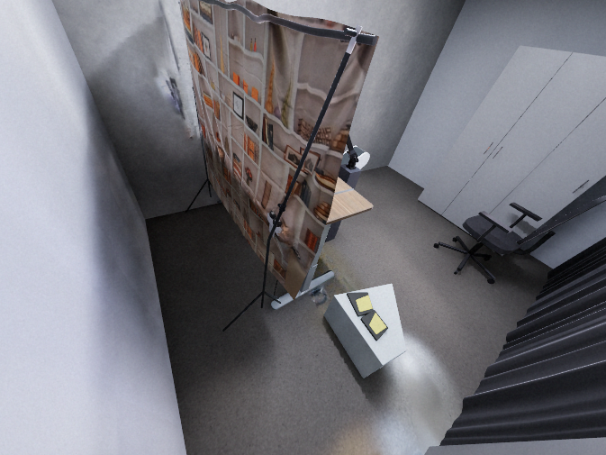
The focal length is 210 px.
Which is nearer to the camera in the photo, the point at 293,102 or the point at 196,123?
the point at 293,102

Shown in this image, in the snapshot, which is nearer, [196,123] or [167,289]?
[167,289]

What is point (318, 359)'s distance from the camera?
153.0 centimetres

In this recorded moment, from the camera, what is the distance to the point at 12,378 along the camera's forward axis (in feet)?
0.983

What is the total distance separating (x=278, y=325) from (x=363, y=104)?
279.9 centimetres

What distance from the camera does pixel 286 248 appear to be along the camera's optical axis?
44.89 inches

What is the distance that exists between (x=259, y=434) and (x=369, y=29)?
3464 mm

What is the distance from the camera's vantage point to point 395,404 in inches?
56.46

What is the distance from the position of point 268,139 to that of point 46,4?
1.289 meters

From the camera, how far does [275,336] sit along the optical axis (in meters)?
1.577

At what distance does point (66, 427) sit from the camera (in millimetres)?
376

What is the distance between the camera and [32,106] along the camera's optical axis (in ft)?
1.811

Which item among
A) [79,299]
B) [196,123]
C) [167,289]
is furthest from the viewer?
[196,123]

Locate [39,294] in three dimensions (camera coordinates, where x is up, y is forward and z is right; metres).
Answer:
(-0.124, 0.393, -0.505)

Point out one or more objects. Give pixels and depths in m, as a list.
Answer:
- light grey box (365, 341): 1.366 m

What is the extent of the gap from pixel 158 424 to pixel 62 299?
69.6 cm

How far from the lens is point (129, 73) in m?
1.374

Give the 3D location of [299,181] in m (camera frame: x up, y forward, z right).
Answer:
(0.203, 0.895, -0.018)
